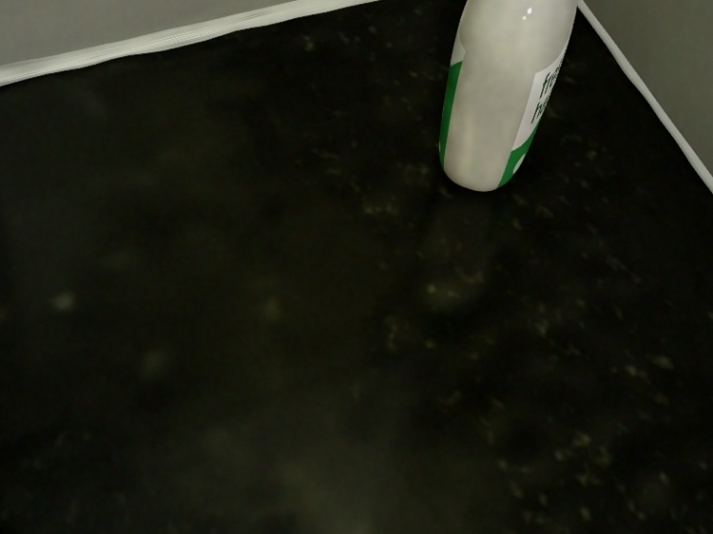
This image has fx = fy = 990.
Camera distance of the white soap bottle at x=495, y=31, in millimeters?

386 millimeters

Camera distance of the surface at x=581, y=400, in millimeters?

419 millimeters

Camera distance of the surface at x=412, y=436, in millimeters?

405 millimeters

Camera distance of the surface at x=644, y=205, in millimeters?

477 millimeters

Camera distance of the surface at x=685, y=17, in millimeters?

469 millimeters

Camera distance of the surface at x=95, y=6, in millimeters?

481 millimeters

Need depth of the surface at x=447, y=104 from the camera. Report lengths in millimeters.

435 millimeters

